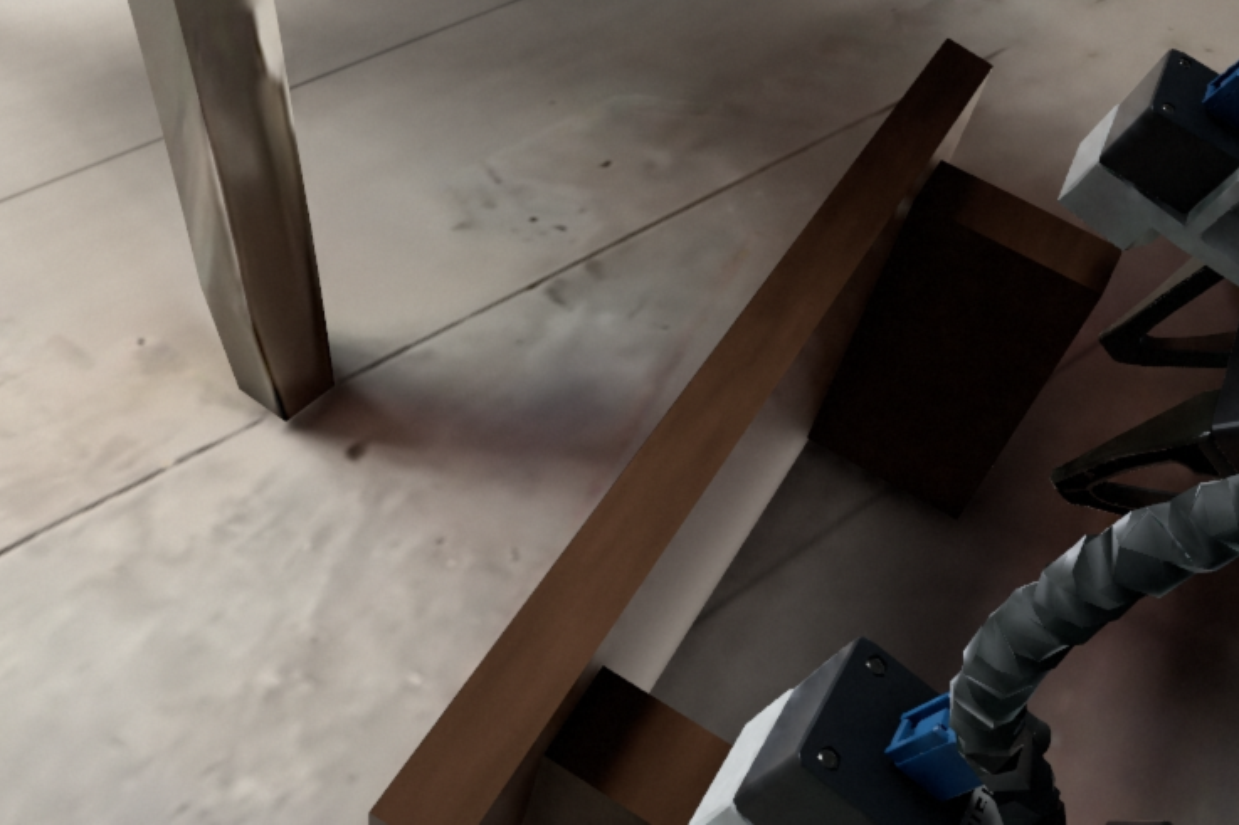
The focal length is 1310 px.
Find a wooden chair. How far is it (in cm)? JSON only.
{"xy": [247, 133], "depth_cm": 42.5}
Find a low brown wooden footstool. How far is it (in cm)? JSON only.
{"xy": [965, 315], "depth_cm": 43.0}
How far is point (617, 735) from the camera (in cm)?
28.3
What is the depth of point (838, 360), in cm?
45.8
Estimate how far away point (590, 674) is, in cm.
28.2
